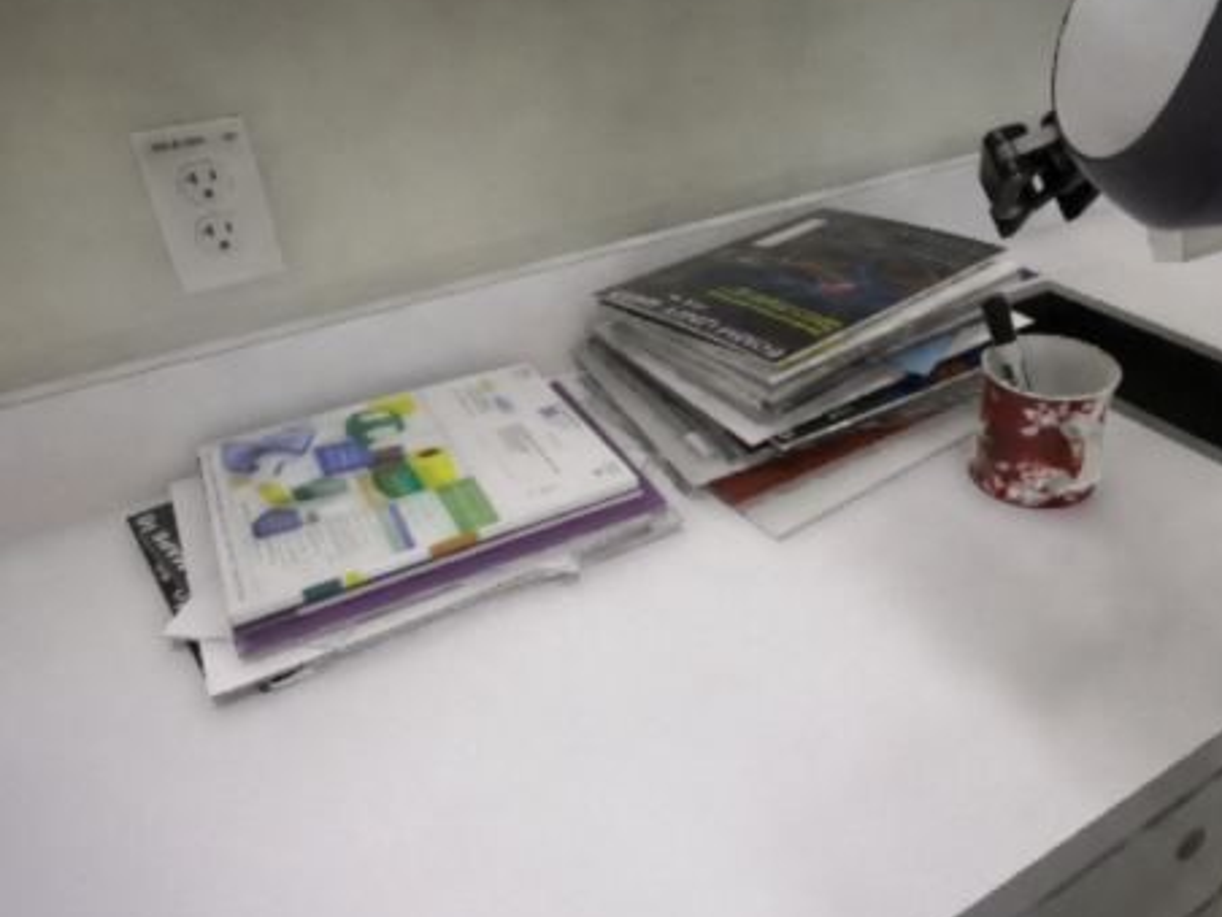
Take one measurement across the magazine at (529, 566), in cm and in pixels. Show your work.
Physical span ≈ 20.3 cm
Endpoints: (348, 637), (651, 520)
Span in the image = sqrt((651 - 348)^2 + (637 - 520)^2) = 325 px
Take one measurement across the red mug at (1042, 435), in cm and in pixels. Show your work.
Physical span ≈ 13.0 cm
Endpoints: (1033, 508), (1055, 335)
Span in the image = sqrt((1055 - 1033)^2 + (508 - 335)^2) = 174 px
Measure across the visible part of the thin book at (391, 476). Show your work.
Physical span ≈ 26.0 cm
Endpoints: (214, 537), (575, 413)
Span in the image = sqrt((575 - 214)^2 + (537 - 413)^2) = 382 px
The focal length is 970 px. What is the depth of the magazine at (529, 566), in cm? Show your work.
Distance = focal length * physical span / span in the image = 970 * 20.3 / 325 = 60.6 cm
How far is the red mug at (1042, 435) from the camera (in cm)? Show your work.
Distance = focal length * physical span / span in the image = 970 * 13.0 / 174 = 72.5 cm
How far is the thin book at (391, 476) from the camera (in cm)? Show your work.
Distance = focal length * physical span / span in the image = 970 * 26.0 / 382 = 66.0 cm
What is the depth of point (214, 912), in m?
0.450
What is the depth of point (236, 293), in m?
0.736
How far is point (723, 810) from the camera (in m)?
0.486
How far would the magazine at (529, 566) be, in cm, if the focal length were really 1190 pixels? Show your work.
Distance = focal length * physical span / span in the image = 1190 * 20.3 / 325 = 74.3 cm
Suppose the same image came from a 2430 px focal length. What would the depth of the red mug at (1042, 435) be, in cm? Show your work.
Distance = focal length * physical span / span in the image = 2430 * 13.0 / 174 = 181.6 cm
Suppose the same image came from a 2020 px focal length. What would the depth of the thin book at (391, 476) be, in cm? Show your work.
Distance = focal length * physical span / span in the image = 2020 * 26.0 / 382 = 137.5 cm
